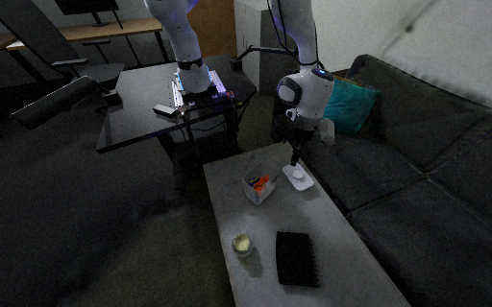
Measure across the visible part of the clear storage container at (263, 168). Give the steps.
Physical span: about 19.8 cm
Endpoints: (246, 195), (275, 165)
Span in the image = sqrt((275 - 246)^2 + (195 - 165)^2) = 42 px
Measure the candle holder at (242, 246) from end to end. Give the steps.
Physical span: about 7.8 cm
Endpoints: (232, 245), (252, 245)
Span in the image = 252 - 232 = 20 px
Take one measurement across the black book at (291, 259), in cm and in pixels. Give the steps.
Physical span: about 14.1 cm
Endpoints: (276, 259), (313, 259)
Span in the image = 313 - 276 = 37 px
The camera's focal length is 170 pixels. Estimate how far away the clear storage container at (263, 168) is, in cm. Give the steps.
Distance = focal length * physical span / span in the image = 170 * 19.8 / 42 = 80.1 cm
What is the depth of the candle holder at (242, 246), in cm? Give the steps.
Distance = focal length * physical span / span in the image = 170 * 7.8 / 20 = 66.3 cm
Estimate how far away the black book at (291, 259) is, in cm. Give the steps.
Distance = focal length * physical span / span in the image = 170 * 14.1 / 37 = 64.8 cm
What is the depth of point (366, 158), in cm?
100.7
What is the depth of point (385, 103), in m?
1.037
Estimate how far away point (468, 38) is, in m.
0.829
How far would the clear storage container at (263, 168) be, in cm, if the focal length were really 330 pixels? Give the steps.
Distance = focal length * physical span / span in the image = 330 * 19.8 / 42 = 155.6 cm
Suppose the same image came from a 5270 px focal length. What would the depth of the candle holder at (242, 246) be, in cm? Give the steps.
Distance = focal length * physical span / span in the image = 5270 * 7.8 / 20 = 2055.3 cm
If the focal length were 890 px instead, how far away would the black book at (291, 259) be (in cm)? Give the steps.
Distance = focal length * physical span / span in the image = 890 * 14.1 / 37 = 339.2 cm
